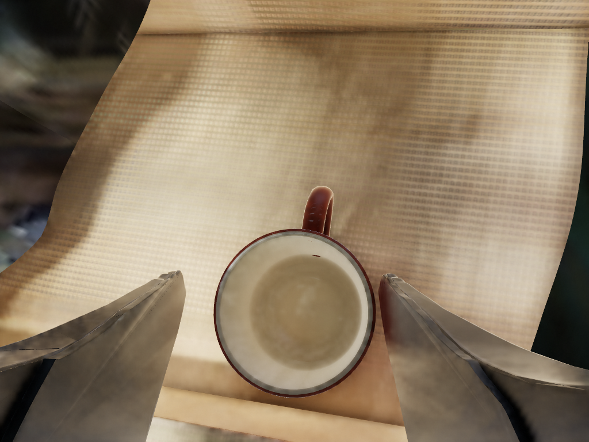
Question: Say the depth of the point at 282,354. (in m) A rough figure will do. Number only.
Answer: 0.18

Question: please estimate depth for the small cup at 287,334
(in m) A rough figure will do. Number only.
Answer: 0.19

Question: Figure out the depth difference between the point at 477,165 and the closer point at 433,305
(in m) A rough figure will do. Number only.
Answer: 0.09

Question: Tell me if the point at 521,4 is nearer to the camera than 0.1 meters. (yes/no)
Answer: no

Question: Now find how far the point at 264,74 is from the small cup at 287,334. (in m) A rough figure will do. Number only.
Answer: 0.15

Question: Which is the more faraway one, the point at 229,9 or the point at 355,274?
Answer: point at 229,9

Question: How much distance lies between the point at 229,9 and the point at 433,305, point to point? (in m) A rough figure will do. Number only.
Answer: 0.20

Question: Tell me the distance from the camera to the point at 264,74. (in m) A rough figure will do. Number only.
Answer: 0.23

